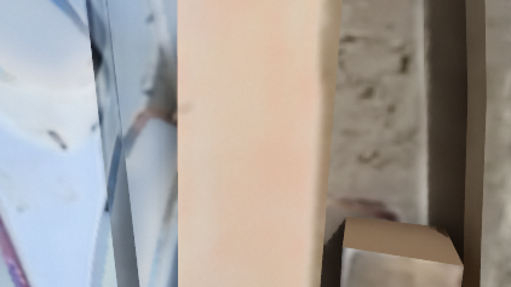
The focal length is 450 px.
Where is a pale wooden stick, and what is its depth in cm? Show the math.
Pixel: (259, 67)
Edge pixels: (178, 170), (329, 170)
Apparent size = 329 - 178 = 151 px
Actual size ≈ 2.6 cm
Depth = focal length * actual size / apparent size = 450 * 2.6 / 151 = 7.7 cm
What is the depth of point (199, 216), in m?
0.079
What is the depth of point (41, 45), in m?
0.172
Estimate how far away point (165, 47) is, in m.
0.168
